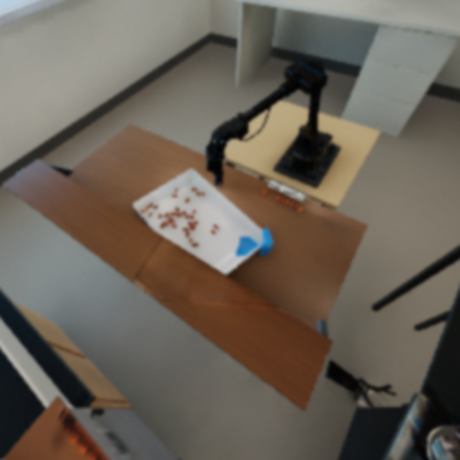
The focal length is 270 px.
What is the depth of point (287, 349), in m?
0.525
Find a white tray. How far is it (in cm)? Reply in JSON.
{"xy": [221, 249], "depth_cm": 79.4}
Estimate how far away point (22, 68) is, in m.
1.873
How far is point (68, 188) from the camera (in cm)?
82.6
